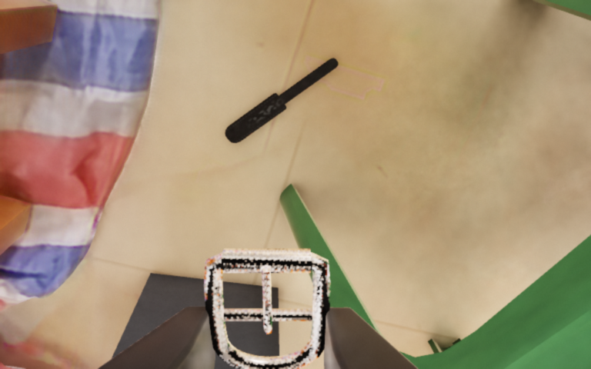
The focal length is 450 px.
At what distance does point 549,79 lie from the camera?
1.419ft

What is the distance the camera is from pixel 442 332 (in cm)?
54.0

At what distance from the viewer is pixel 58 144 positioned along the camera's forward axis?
16.01 inches

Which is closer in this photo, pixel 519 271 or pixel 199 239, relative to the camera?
pixel 199 239

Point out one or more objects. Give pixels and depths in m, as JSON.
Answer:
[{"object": "small silver metal buckle", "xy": [213, 291], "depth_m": 0.067}, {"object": "single black strap", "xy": [245, 130], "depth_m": 0.434}]

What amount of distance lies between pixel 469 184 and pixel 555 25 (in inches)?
6.52

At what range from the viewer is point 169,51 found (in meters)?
0.408

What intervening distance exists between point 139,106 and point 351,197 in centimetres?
22.5

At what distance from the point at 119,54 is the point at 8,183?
0.567 feet

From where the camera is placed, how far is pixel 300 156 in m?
0.450

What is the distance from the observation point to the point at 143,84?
40.7 centimetres

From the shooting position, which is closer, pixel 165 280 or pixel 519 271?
pixel 165 280

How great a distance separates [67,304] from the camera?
1.646 feet

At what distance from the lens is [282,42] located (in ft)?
1.342

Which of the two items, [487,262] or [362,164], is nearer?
[362,164]

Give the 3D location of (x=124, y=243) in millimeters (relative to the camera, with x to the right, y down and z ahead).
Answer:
(-181, 62, 477)

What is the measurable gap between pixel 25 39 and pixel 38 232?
196mm

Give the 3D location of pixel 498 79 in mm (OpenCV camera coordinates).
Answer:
(193, -100, 430)
